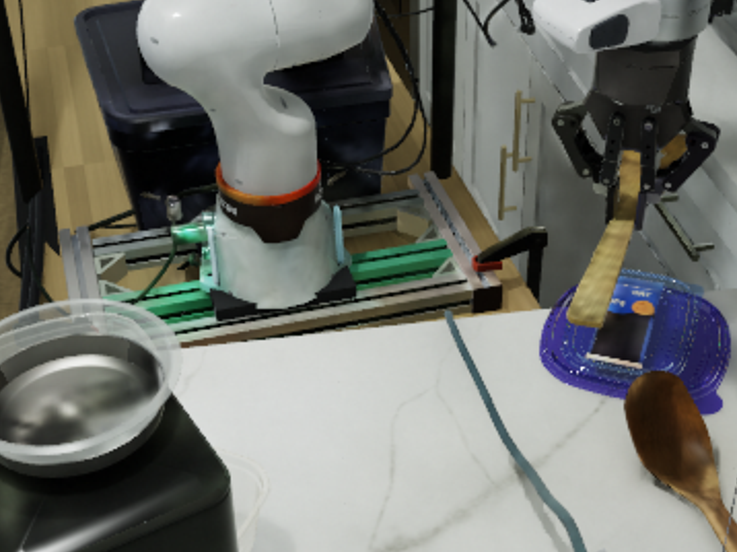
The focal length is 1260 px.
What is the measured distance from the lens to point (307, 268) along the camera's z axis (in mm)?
1480

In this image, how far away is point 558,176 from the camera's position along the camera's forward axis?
2153 mm

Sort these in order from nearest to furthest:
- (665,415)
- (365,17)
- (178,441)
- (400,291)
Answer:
(178,441), (665,415), (365,17), (400,291)

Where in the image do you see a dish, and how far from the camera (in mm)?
(40, 373), 746 mm

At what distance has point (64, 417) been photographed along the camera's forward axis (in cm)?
71.6

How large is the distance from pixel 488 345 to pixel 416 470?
7.16 inches

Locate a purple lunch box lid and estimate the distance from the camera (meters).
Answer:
(717, 349), 1.158 meters

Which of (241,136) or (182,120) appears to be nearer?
(241,136)

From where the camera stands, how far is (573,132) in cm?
101.0

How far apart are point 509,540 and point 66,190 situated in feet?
3.358

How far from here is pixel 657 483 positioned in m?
1.020

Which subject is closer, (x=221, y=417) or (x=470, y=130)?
(x=221, y=417)

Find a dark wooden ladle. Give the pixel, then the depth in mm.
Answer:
(663, 421), 1043 mm

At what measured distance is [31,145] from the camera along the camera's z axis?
1713mm

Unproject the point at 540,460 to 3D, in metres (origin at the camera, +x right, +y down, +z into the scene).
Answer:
(0.144, 0.154, 1.045)

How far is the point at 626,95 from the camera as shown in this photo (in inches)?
37.35

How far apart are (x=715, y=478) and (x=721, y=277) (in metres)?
0.571

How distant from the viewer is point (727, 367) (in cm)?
113.9

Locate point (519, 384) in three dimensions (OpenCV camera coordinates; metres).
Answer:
(0.136, 0.097, 1.127)

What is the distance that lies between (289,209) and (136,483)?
2.533ft
